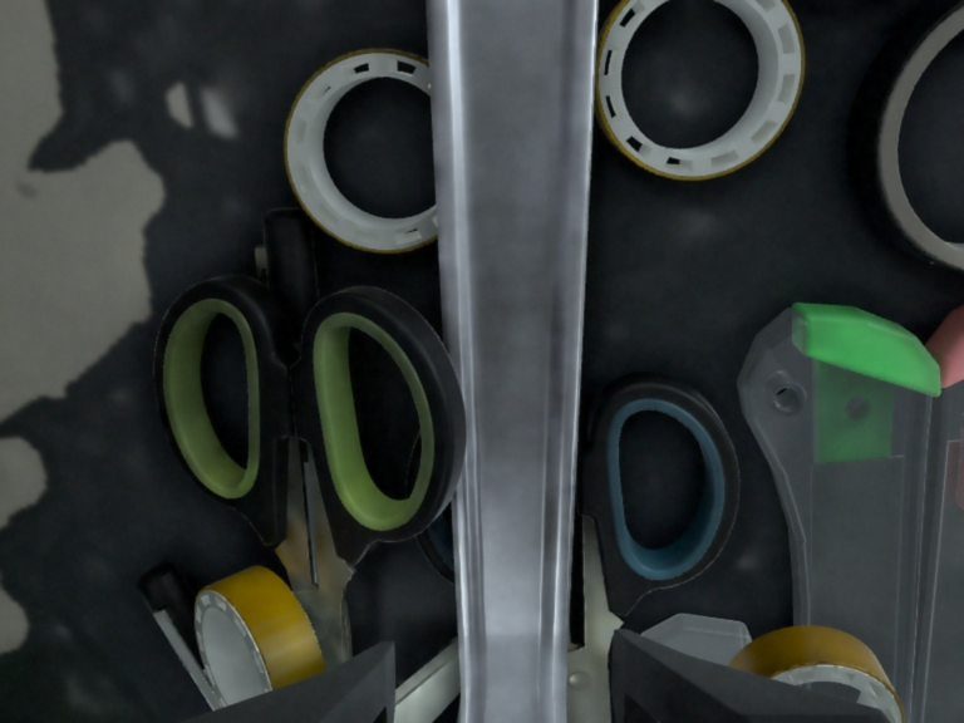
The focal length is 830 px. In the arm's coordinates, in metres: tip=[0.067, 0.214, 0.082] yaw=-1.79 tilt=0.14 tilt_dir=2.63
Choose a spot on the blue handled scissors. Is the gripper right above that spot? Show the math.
Blue handled scissors: at (635, 575)
Spot straight below the gripper: (503, 646)
Offset right in the image ≈ 0.028 m
Offset up in the image ≈ 0.014 m
Image right, in the arm's axes = (cos(yaw), sin(yaw)) = (cos(-1.79), sin(-1.79)) = (-0.217, -0.976)
Image up, in the arm's axes = (-sin(yaw), cos(yaw)) = (0.976, -0.217)
Move = offset right * image right + offset up * image up = 0.028 * (-0.217, -0.976) + 0.014 * (0.976, -0.217) = (0.008, -0.030) m
Goal = tip + move = (0.067, 0.214) + (0.008, -0.030) = (0.075, 0.184) m
Length of the move = sqrt(0.008^2 + (-0.030)^2) = 0.031 m
Lined up (within 0.02 m)? 0.031 >= 0.02, so no
